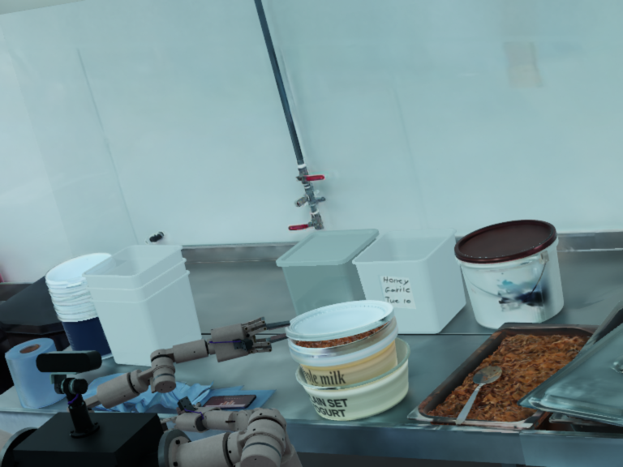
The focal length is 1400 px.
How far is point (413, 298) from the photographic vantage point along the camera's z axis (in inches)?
155.02

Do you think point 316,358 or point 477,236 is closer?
point 316,358

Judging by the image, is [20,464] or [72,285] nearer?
[20,464]

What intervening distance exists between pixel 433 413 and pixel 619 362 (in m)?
0.477

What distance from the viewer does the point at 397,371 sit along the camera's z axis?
355.7 cm

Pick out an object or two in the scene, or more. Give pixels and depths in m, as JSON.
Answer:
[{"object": "white square tub", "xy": [401, 282], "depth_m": 3.932}, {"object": "white round bucket lid", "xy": [302, 326], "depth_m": 3.627}]

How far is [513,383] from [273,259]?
5.283 feet

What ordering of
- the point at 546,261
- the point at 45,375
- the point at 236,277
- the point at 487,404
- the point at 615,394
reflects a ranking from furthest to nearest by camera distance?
the point at 236,277 > the point at 45,375 > the point at 546,261 > the point at 487,404 > the point at 615,394

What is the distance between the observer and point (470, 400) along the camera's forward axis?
3.377 metres

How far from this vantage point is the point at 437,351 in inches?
151.37

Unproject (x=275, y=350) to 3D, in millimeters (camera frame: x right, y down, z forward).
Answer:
(-106, 346, 4130)

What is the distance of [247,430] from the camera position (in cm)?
301.8

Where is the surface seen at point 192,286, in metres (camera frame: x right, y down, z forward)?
(-0.412, 0.184, 4.857)

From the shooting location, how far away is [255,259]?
4.950m

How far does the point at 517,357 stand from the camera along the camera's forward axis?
3.589m

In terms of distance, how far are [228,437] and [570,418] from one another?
0.778 metres

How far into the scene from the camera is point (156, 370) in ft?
11.656

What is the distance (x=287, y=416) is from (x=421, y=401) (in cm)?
36.4
